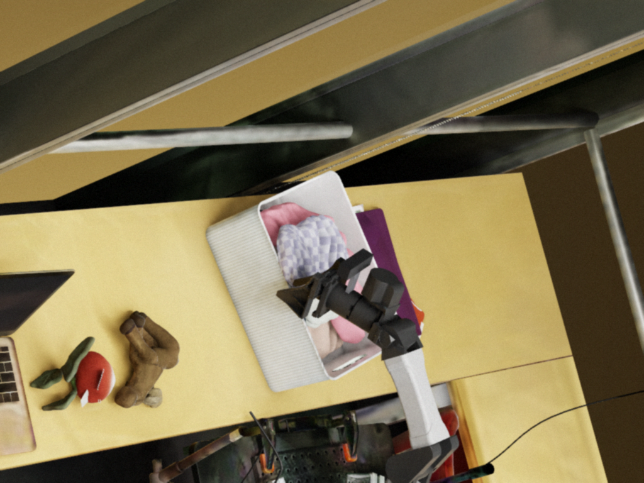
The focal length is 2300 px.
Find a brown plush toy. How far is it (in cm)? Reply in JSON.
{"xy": [153, 343], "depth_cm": 439.3}
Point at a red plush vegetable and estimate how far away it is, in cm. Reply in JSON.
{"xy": [87, 380], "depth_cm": 421.0}
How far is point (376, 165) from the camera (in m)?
5.982
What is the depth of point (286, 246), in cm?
452.4
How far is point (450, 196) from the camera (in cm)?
531.2
